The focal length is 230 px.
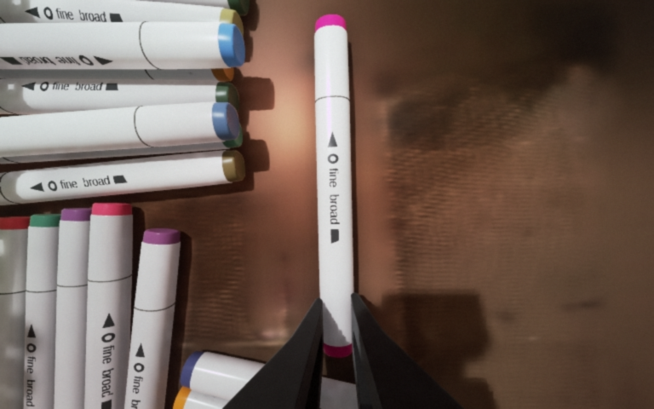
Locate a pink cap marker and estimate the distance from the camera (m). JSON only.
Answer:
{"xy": [331, 183], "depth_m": 0.098}

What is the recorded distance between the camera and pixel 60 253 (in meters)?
0.11

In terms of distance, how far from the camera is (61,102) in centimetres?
10.6

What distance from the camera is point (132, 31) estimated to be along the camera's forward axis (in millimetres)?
88

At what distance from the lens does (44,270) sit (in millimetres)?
108

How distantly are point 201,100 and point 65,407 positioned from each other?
6.23 inches

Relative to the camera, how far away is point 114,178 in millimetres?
104

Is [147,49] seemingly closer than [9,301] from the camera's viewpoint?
Yes

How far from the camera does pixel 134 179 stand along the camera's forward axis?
0.10 m

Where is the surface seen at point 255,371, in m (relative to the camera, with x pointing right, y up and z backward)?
(-0.033, -0.078, -0.106)

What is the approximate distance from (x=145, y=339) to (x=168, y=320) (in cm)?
1.1

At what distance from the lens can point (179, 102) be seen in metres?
0.10

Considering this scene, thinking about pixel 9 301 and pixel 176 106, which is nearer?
pixel 176 106

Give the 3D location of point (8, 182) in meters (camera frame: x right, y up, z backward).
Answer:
(-0.151, 0.010, -0.107)

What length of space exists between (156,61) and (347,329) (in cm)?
13.7

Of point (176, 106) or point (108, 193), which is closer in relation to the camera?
point (176, 106)

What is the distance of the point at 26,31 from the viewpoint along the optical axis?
0.296 ft

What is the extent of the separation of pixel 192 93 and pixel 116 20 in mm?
50
